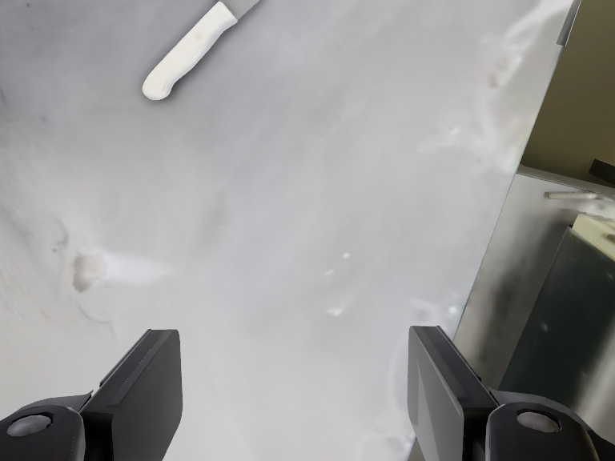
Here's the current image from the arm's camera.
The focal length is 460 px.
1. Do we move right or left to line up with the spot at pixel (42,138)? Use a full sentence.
Compared with the jaws, the spot at pixel (42,138) is off to the left.
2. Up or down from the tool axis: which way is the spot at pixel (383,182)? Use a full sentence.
For pointing at the spot at pixel (383,182), the required vertical shift in the end effector's frame is up.
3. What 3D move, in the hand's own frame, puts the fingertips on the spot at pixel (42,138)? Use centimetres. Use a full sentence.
In the end effector's own frame, reaching the spot at pixel (42,138) takes a move of 22 cm left, 7 cm up and 29 cm forward.
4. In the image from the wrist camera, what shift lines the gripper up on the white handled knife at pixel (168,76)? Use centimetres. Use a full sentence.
Getting the TCP in line with the white handled knife takes 10 cm left and 11 cm up.
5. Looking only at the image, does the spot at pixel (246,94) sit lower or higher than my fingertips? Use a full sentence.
In the image, the spot at pixel (246,94) appears higher than the fingertips.
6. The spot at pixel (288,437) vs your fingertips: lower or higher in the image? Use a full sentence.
In the image, the spot at pixel (288,437) appears lower than the fingertips.
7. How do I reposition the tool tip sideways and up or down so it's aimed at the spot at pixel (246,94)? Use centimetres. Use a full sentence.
The alignment correction needed for the spot at pixel (246,94) in the gripper's frame is 5 cm left and 10 cm up.
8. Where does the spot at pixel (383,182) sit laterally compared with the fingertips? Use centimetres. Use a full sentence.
Compared with the fingertips, the spot at pixel (383,182) sits off to the side by 7 cm right.
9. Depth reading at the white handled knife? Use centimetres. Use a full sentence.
The depth of the white handled knife is 36 cm.
